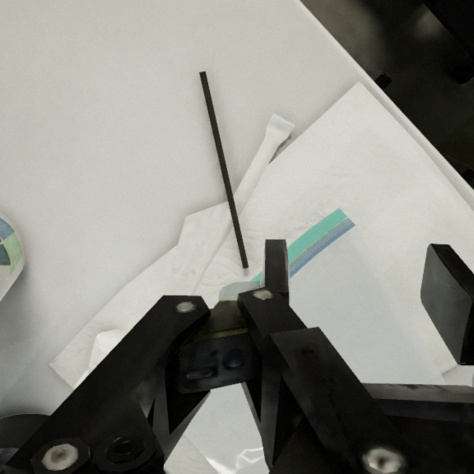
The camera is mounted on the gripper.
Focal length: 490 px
how far is the dark thin stirrer off the gripper centerline, left or right? Answer: left by 51 mm
Lateral offset direction of the surface at (x=211, y=290) relative to the TCP: left or right? Answer: left
State the distance between the gripper fingertips and the surface at (x=230, y=216). Answer: 141 mm
